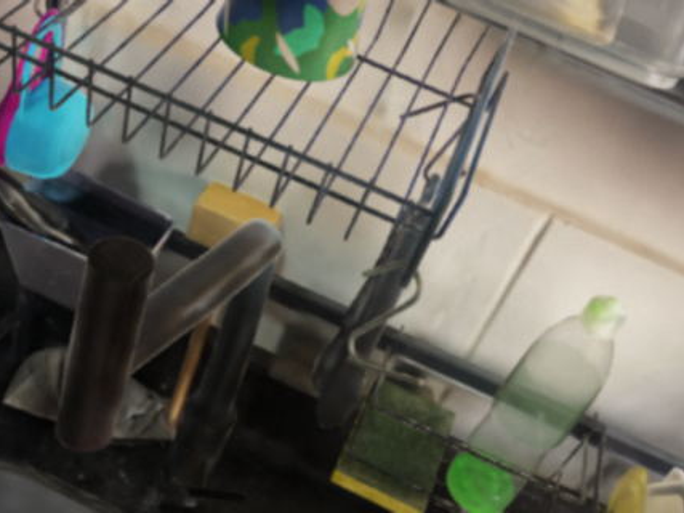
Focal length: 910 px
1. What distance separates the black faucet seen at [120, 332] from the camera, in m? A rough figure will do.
0.46 m
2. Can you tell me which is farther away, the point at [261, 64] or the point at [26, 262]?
the point at [26, 262]
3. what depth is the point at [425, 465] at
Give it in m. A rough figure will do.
0.72 m
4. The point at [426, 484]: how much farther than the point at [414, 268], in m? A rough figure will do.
0.30 m
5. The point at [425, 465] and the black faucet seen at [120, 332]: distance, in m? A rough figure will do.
0.34 m
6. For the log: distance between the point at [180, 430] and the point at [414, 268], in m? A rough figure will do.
0.43 m
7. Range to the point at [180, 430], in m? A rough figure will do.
0.77 m
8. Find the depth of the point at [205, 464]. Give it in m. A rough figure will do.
0.77 m
